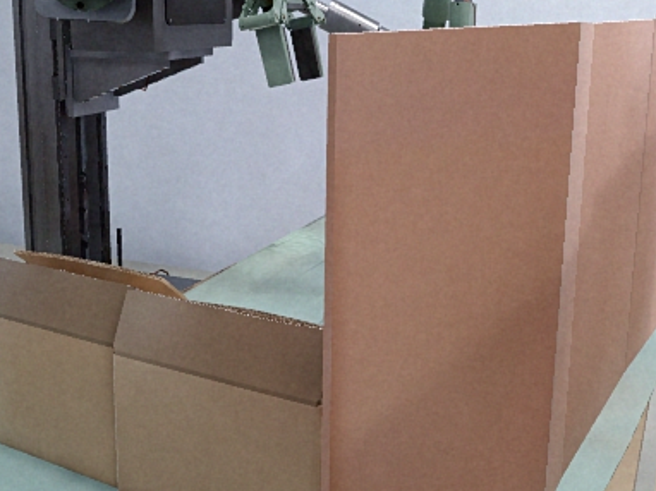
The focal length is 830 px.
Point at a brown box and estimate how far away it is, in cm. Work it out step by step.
Pixel: (31, 335)
Edges: (19, 451), (90, 261)
Apparent size = √((90 − 19)² + (451 − 261)²) = 203 px
True size ≈ 19.5 cm
Distance from the camera = focal length × true size / apparent size = 830 × 19.5 / 203 = 79.7 cm
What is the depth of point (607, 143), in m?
0.793
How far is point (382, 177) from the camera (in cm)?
53.6
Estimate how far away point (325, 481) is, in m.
0.530
